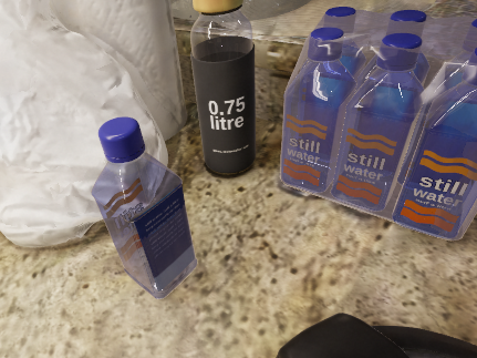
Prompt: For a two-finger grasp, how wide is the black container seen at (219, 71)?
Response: around 7.0 cm

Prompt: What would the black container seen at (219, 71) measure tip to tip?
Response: around 19.1 cm

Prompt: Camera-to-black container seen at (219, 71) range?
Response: around 38.4 cm

